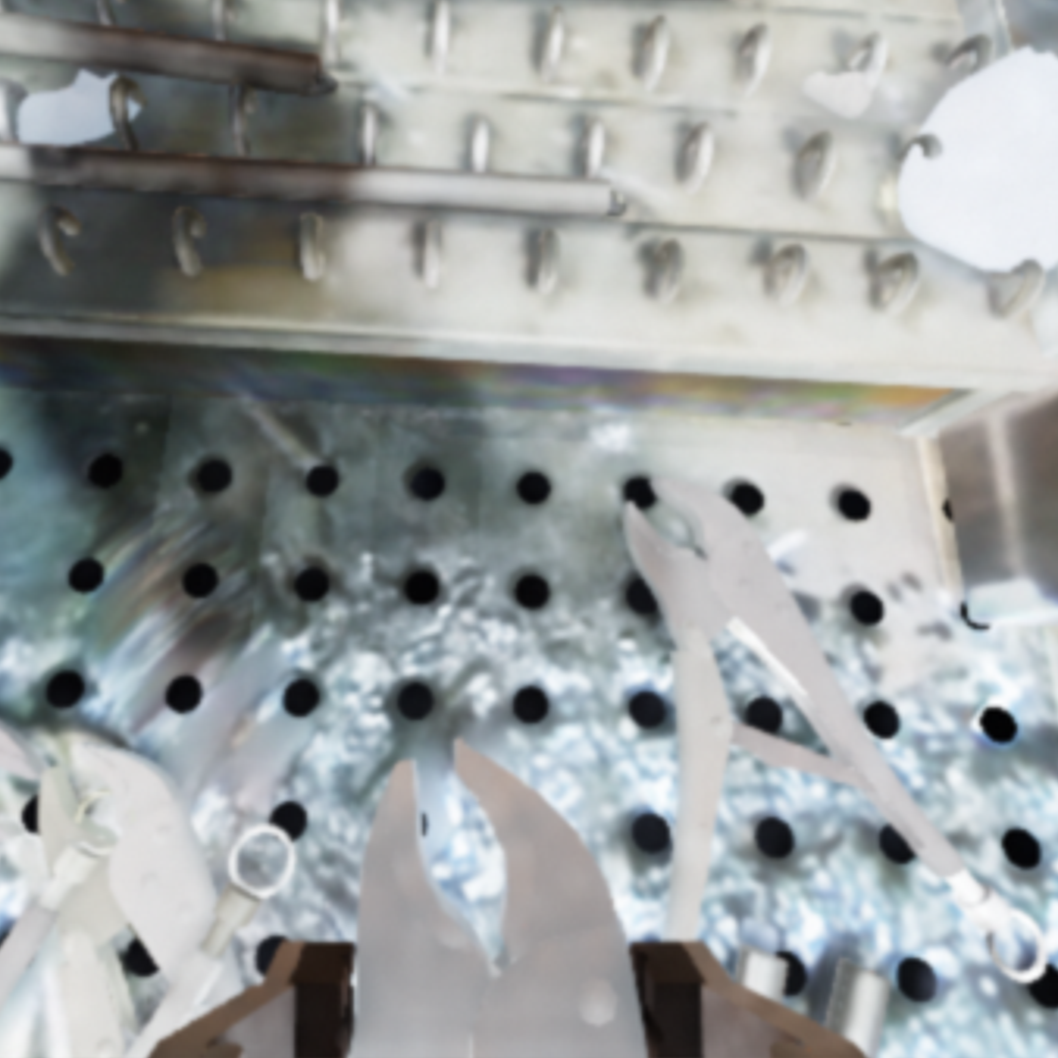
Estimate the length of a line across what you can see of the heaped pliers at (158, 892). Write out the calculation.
Physical span ~ 5.8 cm
Edges: (59, 907), (212, 884)
Span in pixels = sqrt((212 - 59)**2 + (907 - 884)**2) = 155 px
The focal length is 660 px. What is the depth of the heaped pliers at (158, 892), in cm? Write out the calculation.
Distance = focal length * physical span / span in pixels = 660 * 5.8 / 155 = 24.7 cm
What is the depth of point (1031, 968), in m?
0.26
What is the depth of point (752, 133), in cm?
27.5
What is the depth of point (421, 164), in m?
0.27
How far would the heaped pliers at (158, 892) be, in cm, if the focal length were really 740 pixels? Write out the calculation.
Distance = focal length * physical span / span in pixels = 740 * 5.8 / 155 = 27.7 cm
